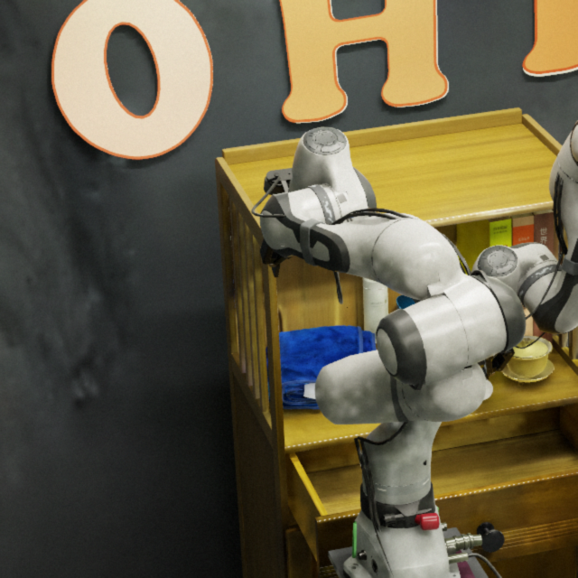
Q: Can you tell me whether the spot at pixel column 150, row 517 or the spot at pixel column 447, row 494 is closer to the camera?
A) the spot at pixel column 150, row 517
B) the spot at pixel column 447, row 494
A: B)
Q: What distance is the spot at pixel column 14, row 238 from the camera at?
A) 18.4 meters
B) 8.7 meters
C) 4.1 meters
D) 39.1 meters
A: C)
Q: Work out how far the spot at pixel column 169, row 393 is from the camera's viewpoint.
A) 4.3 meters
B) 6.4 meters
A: A)
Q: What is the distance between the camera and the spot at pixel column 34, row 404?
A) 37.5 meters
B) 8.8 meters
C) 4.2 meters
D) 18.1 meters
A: C)
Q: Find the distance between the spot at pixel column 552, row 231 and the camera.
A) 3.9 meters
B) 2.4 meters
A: A)
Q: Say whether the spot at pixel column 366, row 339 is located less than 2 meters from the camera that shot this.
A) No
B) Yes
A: A)
